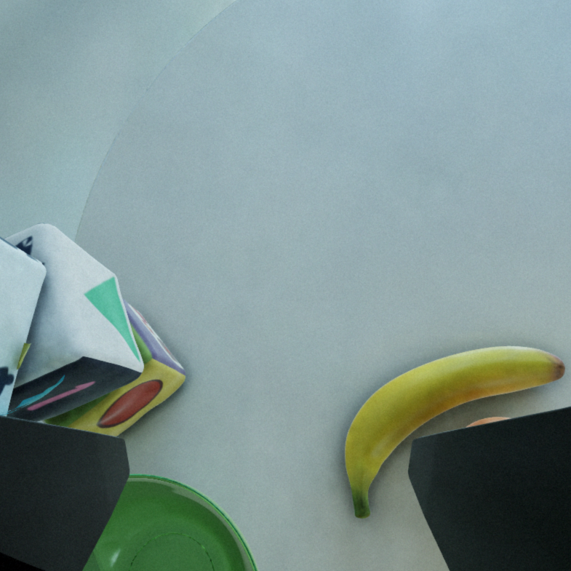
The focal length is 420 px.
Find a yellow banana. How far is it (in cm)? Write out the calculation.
Location: (422, 385)
Edges: (346, 472), (520, 346)
Size in the image = sqrt((520 - 346)^2 + (472 - 346)^2) = 215 px
True size: about 15.2 cm
Distance from the camera = focal length * true size / size in the image = 420 * 15.2 / 215 = 29.7 cm
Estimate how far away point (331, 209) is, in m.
0.384
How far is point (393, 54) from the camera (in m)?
0.435
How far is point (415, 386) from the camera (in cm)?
28.9
